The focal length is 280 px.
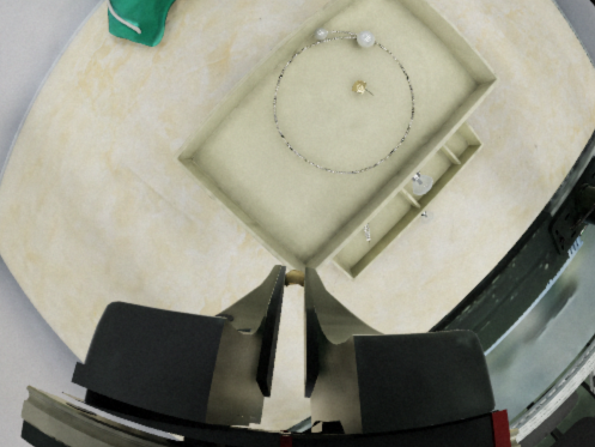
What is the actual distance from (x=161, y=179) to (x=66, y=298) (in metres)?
0.300

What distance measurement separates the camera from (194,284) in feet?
1.140

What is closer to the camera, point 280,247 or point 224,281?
point 280,247

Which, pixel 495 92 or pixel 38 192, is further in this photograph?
pixel 38 192

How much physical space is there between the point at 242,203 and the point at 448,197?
253 mm

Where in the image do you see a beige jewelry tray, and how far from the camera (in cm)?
(267,192), 21.4 cm

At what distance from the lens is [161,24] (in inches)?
10.58

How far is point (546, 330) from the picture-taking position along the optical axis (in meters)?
0.403

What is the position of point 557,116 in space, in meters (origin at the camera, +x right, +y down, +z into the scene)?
(0.403, -0.173, 0.285)

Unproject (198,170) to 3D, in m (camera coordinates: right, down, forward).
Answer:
(-0.075, -0.040, 0.201)

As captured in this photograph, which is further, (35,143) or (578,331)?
(578,331)

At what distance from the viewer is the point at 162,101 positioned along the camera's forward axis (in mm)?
303

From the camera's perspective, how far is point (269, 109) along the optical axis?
202 millimetres

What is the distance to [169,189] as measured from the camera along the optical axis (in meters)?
0.324

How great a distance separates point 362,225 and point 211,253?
0.706ft

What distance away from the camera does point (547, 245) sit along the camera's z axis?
12.81 inches

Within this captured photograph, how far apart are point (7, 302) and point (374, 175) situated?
0.720 meters

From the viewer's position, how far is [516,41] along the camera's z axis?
266 mm
